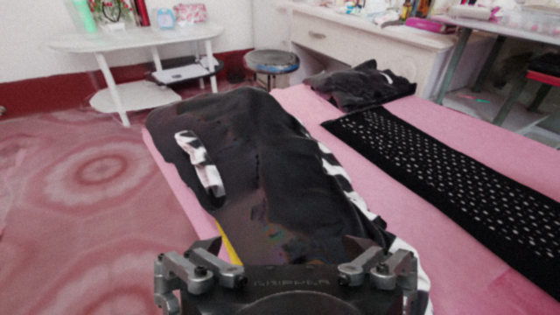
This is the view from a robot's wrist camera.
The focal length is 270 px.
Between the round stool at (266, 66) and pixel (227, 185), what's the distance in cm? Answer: 114.0 cm.
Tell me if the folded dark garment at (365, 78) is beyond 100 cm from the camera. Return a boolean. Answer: False
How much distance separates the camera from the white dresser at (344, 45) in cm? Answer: 123.6 cm.
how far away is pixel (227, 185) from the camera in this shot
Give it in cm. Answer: 41.7 cm.
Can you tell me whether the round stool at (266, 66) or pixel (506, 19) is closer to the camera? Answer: Pixel (506, 19).
